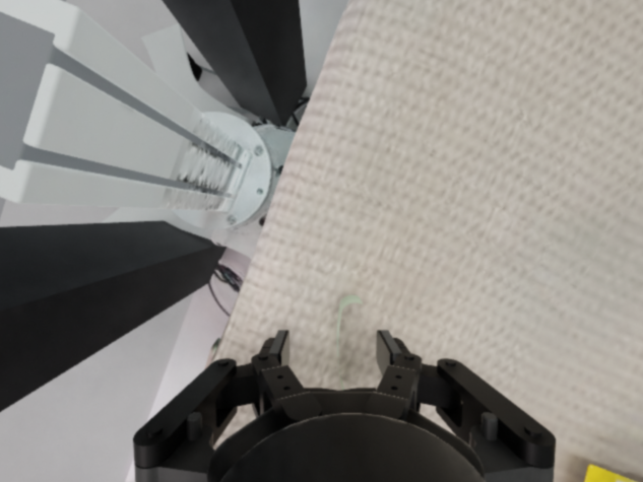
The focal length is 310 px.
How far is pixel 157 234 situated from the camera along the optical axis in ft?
2.123

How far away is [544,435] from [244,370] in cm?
12.2

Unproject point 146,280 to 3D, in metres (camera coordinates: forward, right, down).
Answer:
(0.502, -0.283, 0.064)

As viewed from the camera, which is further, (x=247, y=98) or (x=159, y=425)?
(x=247, y=98)

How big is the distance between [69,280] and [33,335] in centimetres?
6.2

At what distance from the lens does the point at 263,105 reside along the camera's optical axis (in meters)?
0.724

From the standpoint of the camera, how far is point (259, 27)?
1.454ft

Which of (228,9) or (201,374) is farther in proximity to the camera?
(228,9)

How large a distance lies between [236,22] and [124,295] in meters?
0.405

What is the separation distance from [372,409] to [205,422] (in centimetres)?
6.7

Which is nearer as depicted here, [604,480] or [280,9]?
[604,480]

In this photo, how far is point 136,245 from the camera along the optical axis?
1.765 ft

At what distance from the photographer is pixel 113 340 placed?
0.493 meters

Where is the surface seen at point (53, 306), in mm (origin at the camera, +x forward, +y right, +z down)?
(319, -276, 68)

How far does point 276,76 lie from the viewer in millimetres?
608

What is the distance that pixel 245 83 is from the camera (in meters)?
0.632

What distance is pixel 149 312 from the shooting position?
58.3 centimetres

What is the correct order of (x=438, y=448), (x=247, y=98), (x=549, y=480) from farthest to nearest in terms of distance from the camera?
(x=247, y=98)
(x=549, y=480)
(x=438, y=448)

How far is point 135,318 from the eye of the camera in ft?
1.751

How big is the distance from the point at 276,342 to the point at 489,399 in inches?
4.19

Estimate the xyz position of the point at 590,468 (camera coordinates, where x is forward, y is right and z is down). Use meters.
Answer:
(0.208, 0.182, 0.154)

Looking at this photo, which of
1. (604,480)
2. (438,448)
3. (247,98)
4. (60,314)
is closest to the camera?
(438,448)

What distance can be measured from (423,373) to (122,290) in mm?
443
